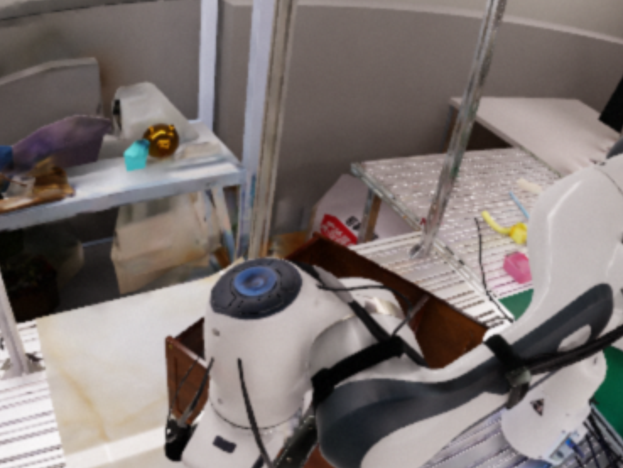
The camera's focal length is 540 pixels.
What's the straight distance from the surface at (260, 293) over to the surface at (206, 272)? Approx. 1.88m
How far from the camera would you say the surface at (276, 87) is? Approx. 0.94m
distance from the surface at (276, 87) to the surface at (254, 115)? Approx. 0.88m
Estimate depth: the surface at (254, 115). Approx. 1.80m
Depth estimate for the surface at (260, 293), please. Approx. 0.39m
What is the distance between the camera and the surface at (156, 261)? Approx. 2.04m
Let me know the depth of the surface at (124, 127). Approx. 1.83m
